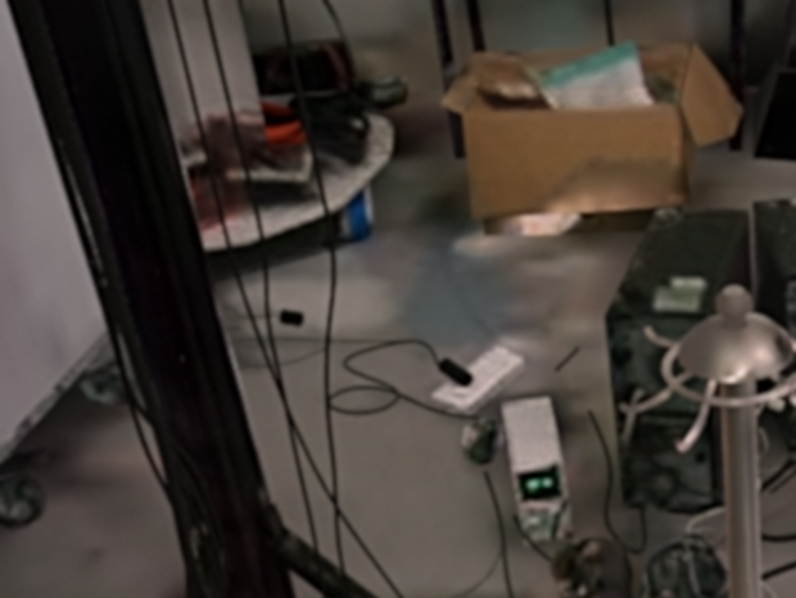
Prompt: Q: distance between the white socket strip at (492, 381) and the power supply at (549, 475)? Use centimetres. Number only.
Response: 49

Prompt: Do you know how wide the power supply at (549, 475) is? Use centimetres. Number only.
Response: 8

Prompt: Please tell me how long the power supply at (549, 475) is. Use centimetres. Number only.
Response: 24

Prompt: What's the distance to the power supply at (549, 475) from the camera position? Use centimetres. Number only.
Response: 228

